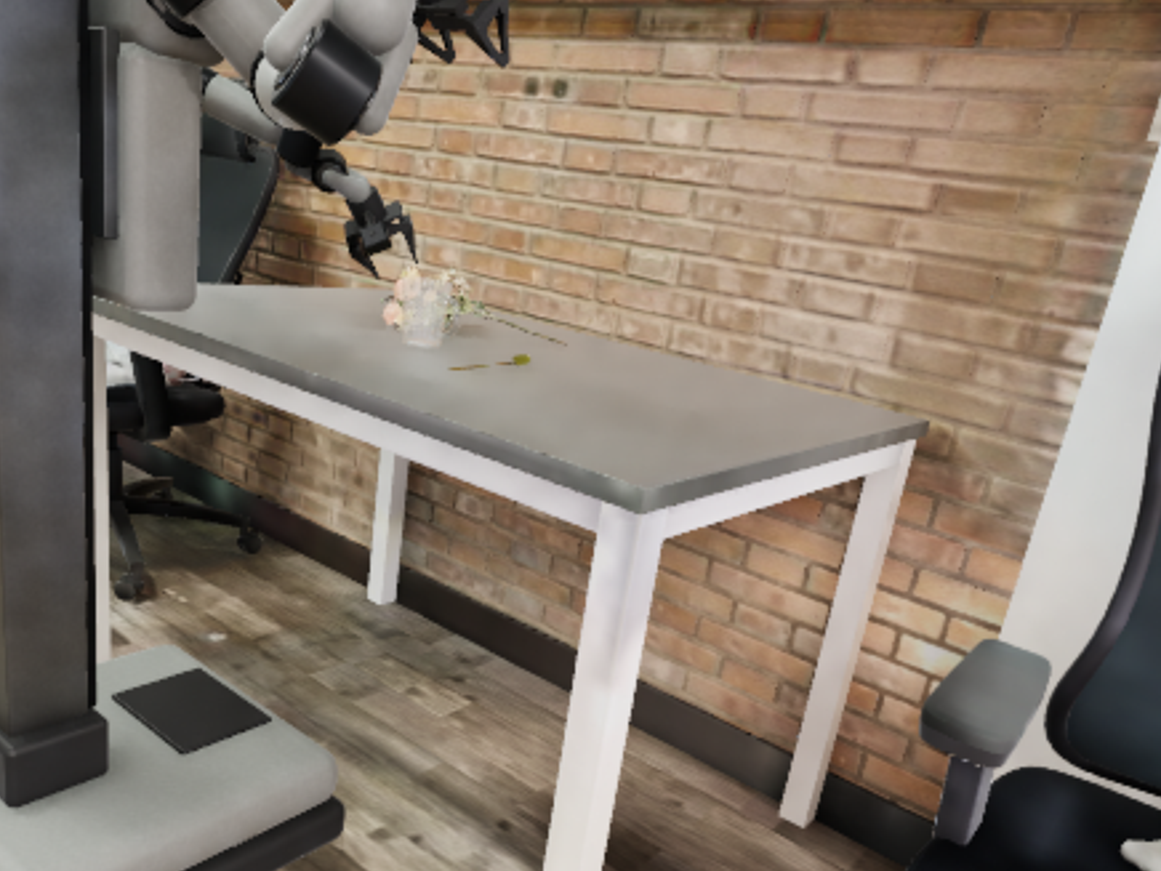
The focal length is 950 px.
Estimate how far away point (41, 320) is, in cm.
105.8
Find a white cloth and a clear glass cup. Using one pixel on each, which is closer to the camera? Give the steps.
White cloth: pixel (1157, 861), depth: about 92.3 cm
Clear glass cup: pixel (427, 302), depth: about 142.7 cm
Comparison: 92.3 < 142.7
Closer: white cloth
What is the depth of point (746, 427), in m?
1.242
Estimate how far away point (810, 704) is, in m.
1.661
